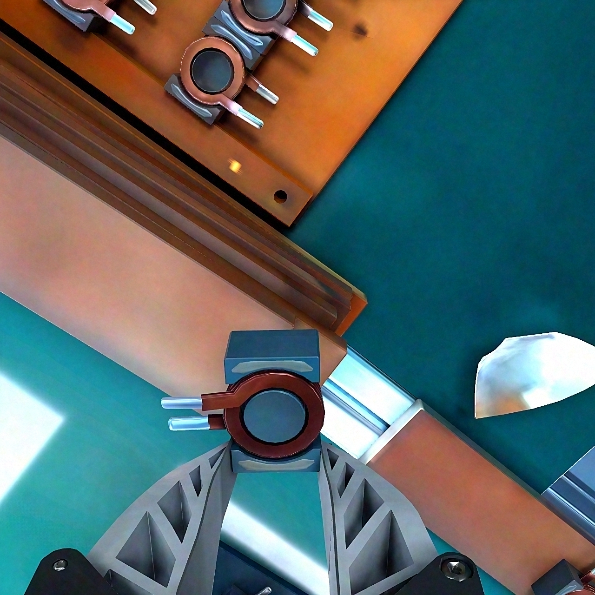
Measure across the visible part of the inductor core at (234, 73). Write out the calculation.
True size ≈ 3.3 cm
Endpoints: (200, 118), (254, 49)
Size in the image = √((254 - 200)² + (118 - 49)²) = 88 px
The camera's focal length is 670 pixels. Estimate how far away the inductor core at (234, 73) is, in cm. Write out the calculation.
Distance = focal length × true size / size in the image = 670 × 3.3 / 88 = 25.1 cm
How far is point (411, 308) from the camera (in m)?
0.310
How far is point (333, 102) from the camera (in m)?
0.271
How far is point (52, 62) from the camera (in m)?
0.283
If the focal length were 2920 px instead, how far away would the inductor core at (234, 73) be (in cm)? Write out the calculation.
Distance = focal length × true size / size in the image = 2920 × 3.3 / 88 = 109.5 cm
